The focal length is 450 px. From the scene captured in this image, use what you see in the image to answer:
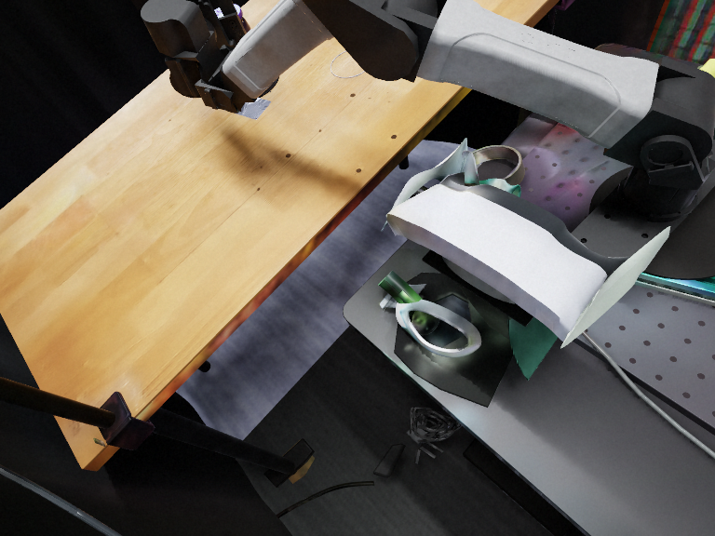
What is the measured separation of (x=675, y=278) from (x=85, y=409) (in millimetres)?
672

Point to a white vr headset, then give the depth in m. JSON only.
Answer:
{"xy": [545, 282], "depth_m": 0.334}

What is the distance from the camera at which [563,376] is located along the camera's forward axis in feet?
1.671

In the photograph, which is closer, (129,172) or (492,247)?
(492,247)

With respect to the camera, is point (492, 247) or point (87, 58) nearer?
point (492, 247)

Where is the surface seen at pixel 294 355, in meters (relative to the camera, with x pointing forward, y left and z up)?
(1.492, 0.216, -0.296)

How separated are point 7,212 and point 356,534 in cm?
114.3

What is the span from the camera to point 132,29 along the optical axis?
105.1 centimetres

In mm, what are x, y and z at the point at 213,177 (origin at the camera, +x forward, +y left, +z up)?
(749, 249, 157)

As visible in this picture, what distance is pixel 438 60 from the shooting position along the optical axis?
424mm

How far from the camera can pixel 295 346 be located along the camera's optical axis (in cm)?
150.8

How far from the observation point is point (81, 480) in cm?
60.4

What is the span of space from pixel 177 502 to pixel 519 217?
2.562 ft

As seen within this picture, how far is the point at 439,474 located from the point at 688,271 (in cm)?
94.1

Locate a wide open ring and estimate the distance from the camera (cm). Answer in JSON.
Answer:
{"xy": [512, 180], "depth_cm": 60.5}

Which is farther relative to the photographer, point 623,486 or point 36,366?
point 36,366

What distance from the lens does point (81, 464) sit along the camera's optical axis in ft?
1.775

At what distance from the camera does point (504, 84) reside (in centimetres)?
43.2

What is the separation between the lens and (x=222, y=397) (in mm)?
1466
